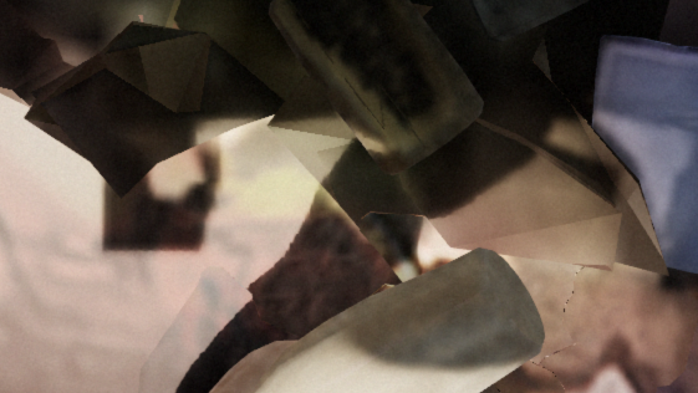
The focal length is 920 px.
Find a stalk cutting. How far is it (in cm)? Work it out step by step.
Location: (390, 59)
Opposite edges: (327, 94), (426, 22)
Apparent size = sqrt((426 - 327)^2 + (94 - 22)^2) = 122 px
True size: about 1.6 cm
Depth = focal length * true size / apparent size = 920 * 1.6 / 122 = 12.1 cm
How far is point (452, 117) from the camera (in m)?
0.120
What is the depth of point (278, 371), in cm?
10.0
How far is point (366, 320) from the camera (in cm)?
9.7
